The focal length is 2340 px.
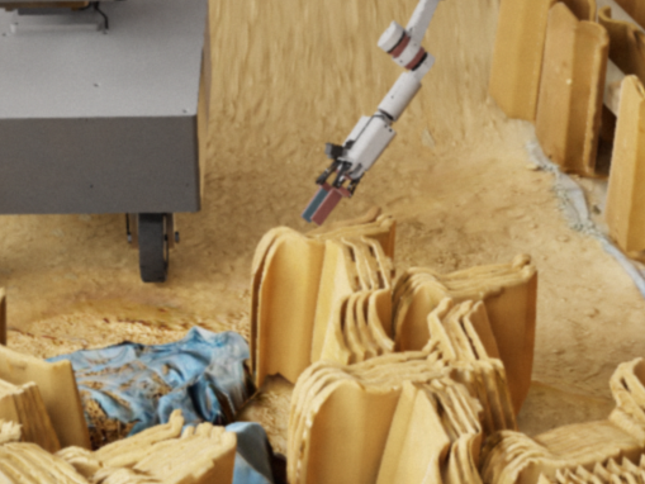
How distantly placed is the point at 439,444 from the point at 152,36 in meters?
1.281

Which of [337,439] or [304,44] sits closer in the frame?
[337,439]

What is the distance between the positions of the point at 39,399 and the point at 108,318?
0.764 metres

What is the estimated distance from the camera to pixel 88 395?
4015mm

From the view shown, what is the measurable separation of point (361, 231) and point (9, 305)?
0.763 metres

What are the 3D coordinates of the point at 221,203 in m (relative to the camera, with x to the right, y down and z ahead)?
(-0.199, -0.076, 4.605)

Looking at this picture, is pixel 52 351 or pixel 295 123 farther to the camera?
pixel 295 123

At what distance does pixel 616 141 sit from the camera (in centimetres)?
440.6

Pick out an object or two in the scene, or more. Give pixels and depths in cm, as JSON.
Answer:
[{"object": "brown clay tile", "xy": [336, 226], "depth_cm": 391.3}]

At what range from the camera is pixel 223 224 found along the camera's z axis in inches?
178.39

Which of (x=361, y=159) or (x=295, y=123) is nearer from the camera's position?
(x=361, y=159)

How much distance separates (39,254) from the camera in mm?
4444

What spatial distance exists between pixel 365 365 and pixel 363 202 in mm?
1077

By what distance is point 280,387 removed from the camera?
4052 millimetres

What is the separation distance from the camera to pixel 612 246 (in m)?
4.436

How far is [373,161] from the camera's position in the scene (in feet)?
12.815

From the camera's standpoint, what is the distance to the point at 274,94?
5.018 meters

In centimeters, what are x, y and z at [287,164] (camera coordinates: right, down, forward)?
(-7.2, -15.8, 474.3)
